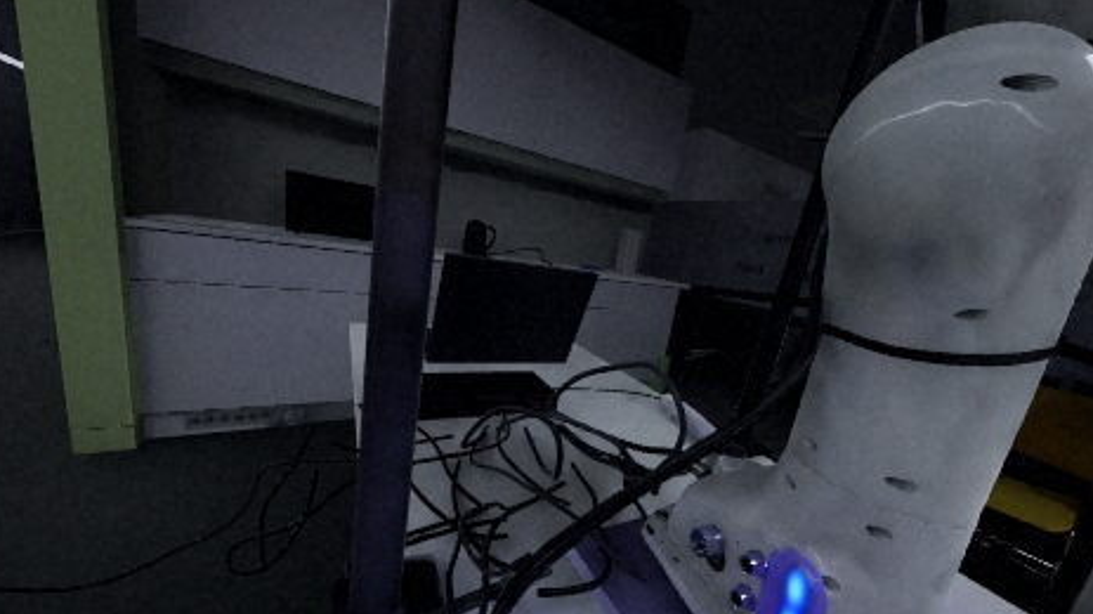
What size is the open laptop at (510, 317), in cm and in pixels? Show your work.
Physical size ≈ 33.9 cm
Edges: (434, 306), (580, 327)
Apparent size = sqrt((580 - 434)^2 + (327 - 306)^2) = 148 px
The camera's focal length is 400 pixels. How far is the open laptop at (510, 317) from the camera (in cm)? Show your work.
Distance = focal length * physical size / apparent size = 400 * 33.9 / 148 = 91.6 cm
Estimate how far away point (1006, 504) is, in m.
1.22
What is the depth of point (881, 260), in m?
0.20
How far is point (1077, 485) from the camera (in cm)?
135.7
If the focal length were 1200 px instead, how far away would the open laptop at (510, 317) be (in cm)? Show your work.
Distance = focal length * physical size / apparent size = 1200 * 33.9 / 148 = 274.9 cm
